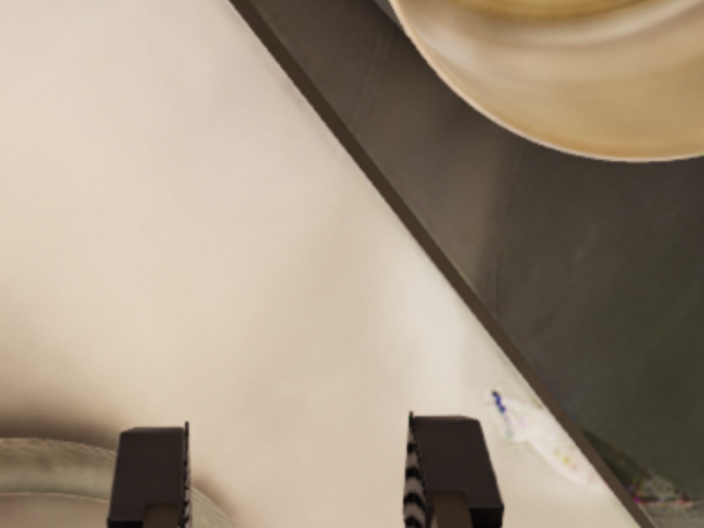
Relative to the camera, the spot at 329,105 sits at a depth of 38 centimetres.
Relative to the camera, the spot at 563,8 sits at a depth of 40 centimetres.
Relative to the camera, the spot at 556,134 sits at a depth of 35 centimetres.
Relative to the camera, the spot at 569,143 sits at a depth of 35 centimetres.
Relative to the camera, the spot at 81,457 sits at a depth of 37 centimetres.
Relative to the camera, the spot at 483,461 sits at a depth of 17 centimetres.
